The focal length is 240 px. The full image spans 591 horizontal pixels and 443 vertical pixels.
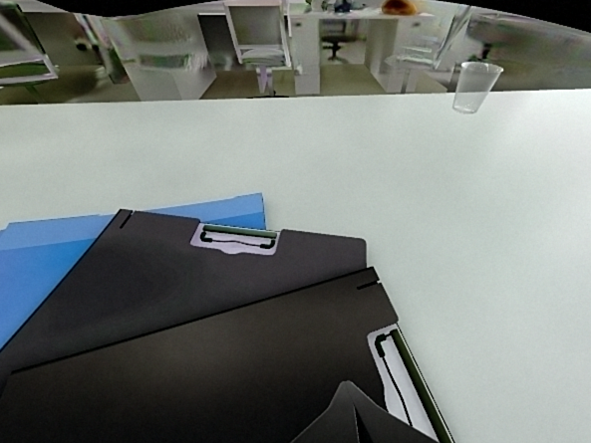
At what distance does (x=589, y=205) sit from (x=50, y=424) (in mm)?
679

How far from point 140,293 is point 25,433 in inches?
4.16

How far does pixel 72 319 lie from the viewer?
0.894 ft

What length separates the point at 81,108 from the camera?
697mm

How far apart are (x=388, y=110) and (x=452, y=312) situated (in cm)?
54.1

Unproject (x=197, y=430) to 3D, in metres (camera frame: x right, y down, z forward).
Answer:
(-0.065, 0.150, 0.203)

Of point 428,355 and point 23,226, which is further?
point 23,226

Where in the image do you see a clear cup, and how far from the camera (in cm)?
(467, 87), 49.8 cm

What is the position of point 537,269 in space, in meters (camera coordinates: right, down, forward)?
(0.309, 0.059, 0.260)

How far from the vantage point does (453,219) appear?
0.324 m

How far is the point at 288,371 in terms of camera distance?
21.6cm

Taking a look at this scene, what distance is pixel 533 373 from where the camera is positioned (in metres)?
0.201

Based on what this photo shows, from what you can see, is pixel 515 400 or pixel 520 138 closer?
pixel 515 400

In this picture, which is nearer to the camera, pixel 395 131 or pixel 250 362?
pixel 250 362

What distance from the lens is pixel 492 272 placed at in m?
0.266

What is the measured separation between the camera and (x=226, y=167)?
46.1 cm

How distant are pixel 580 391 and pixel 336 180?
1.181ft

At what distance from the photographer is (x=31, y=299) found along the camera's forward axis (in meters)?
0.304
